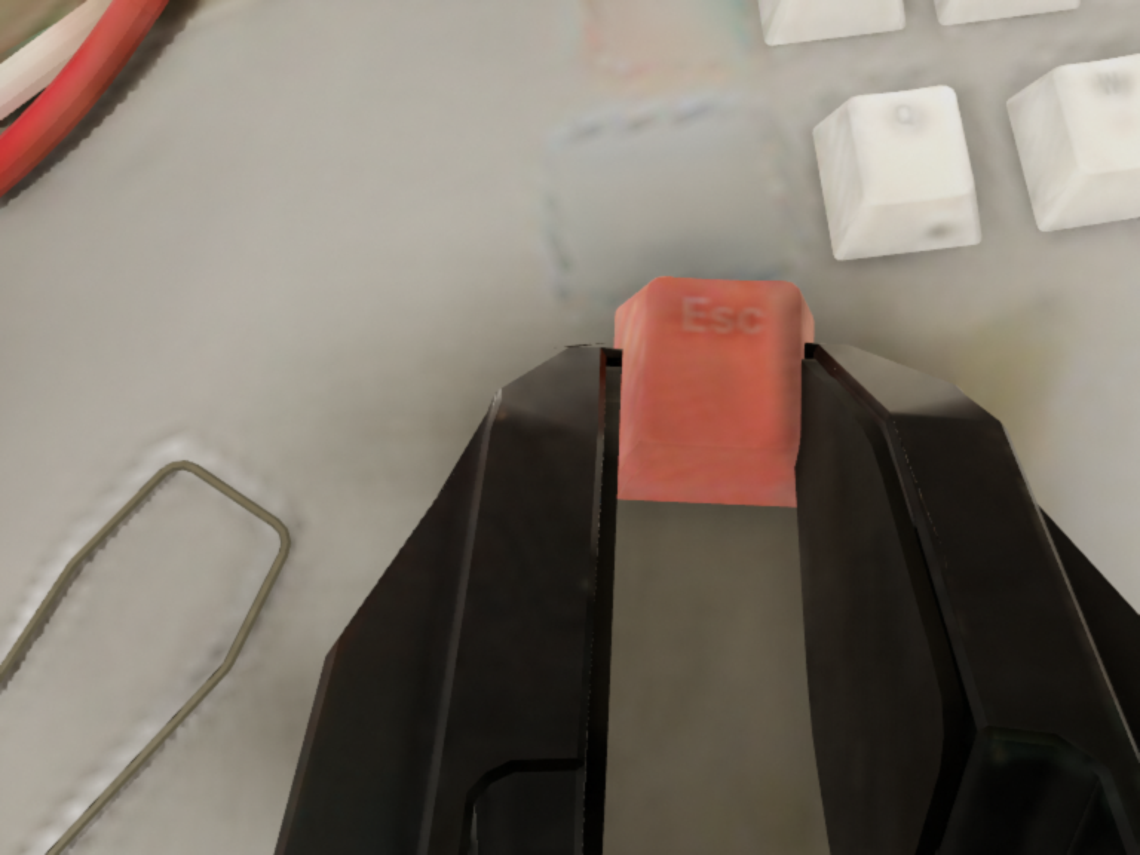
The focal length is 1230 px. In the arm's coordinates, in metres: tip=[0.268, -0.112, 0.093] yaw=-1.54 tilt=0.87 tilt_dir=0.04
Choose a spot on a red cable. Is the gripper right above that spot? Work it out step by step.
Red cable: pixel (64, 94)
Going straight down, the gripper lands at: (695, 462)
Error right in the picture ≈ -0.080 m
Error up in the picture ≈ 0.042 m
Picture right, in the arm's axes = (cos(yaw), sin(yaw)) = (cos(-1.54), sin(-1.54)) = (0.031, -1.000)
Picture up, in the arm's axes = (-sin(yaw), cos(yaw)) = (1.000, 0.031)
Move = error right * picture right + error up * picture up = -0.080 * (0.031, -1.000) + 0.042 * (1.000, 0.031) = (0.040, 0.081) m
New position = tip + move = (0.268, -0.112) + (0.040, 0.081) = (0.308, -0.031) m
Distance to move = sqrt(0.040^2 + 0.081^2) = 0.090 m
Lined up (within 0.02 m)? 0.090 >= 0.02, so no
